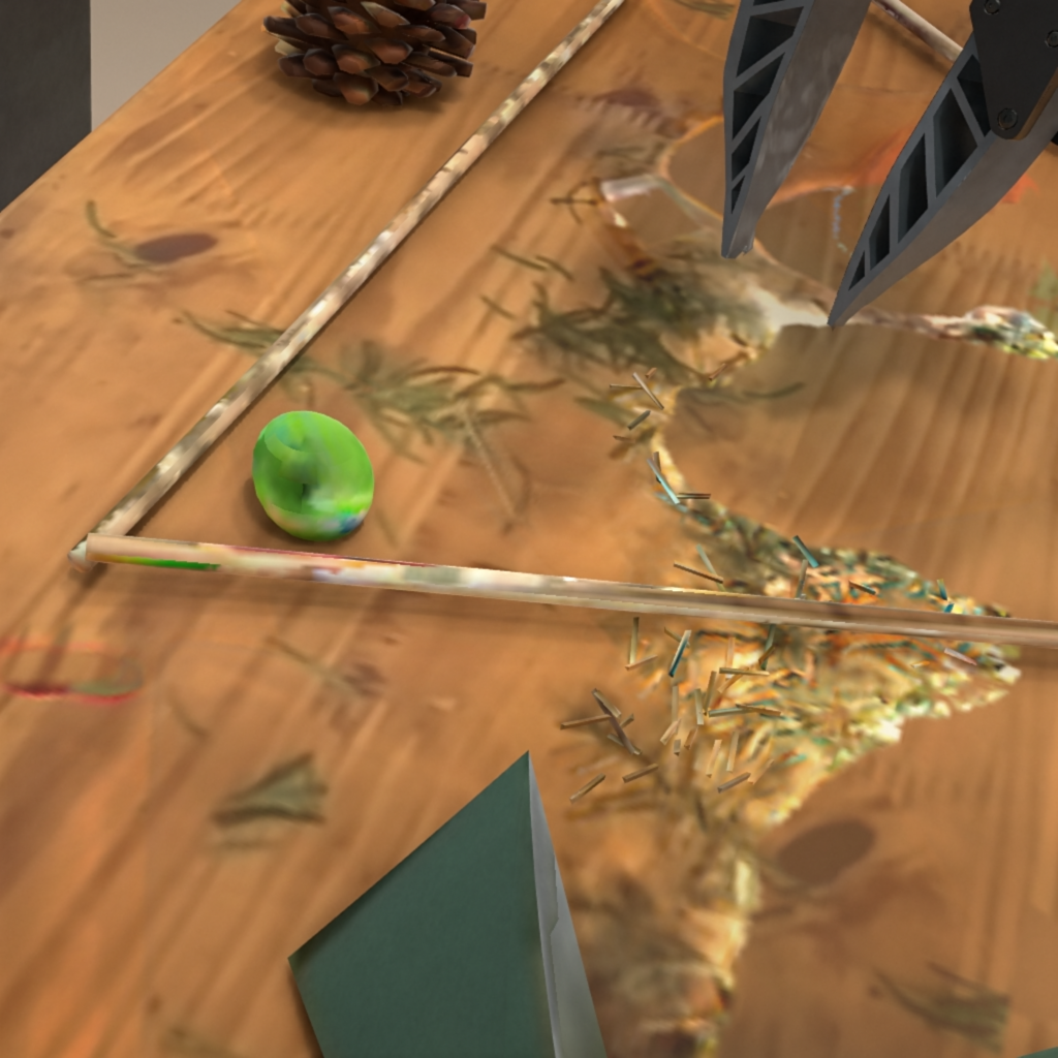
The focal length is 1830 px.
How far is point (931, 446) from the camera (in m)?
0.451
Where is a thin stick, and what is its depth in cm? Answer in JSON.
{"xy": [135, 503], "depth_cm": 38.2}
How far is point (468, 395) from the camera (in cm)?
44.0
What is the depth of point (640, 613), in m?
0.392
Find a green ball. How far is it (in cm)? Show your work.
Location: (311, 453)
Edge pixels: (313, 412), (313, 540)
Span in pixels = 540 - 412 = 128 px
Actual span ≈ 2.7 cm
Distance = focal length · actual span / span in pixels = 1830 · 2.7 / 128 = 38.6 cm
